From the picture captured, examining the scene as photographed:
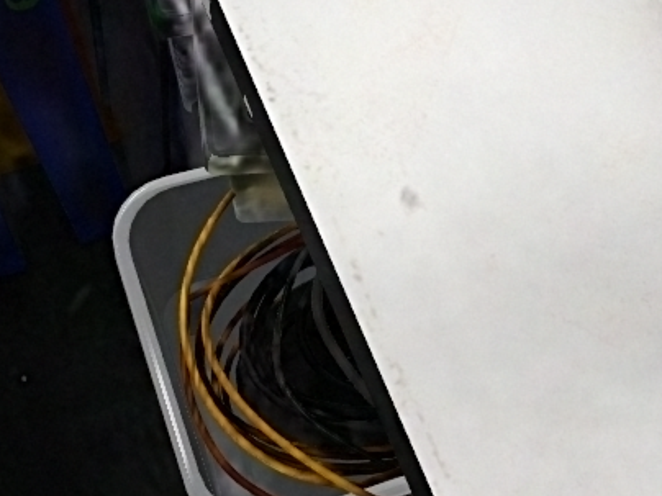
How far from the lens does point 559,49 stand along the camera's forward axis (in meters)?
0.560

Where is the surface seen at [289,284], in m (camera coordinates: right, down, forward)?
(-0.027, 0.024, 0.705)

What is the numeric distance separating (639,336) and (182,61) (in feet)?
1.438

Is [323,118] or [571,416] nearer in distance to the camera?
[571,416]

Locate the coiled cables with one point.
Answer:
(300, 370)

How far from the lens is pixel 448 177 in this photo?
520 mm

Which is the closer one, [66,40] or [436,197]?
[436,197]

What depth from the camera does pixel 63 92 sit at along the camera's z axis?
113.8cm

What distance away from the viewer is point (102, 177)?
131.1cm

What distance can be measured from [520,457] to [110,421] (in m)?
0.947

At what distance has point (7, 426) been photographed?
131.5 centimetres

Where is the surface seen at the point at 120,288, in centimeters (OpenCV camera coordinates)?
(-27.5, 5.4, 141.0)

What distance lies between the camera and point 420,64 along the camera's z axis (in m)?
0.546

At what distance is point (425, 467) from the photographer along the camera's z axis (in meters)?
0.458

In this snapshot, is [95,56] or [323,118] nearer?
[323,118]

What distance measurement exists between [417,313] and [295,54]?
14.7 centimetres

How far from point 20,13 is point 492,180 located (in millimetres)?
639

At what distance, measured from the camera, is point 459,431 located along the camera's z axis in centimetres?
46.6
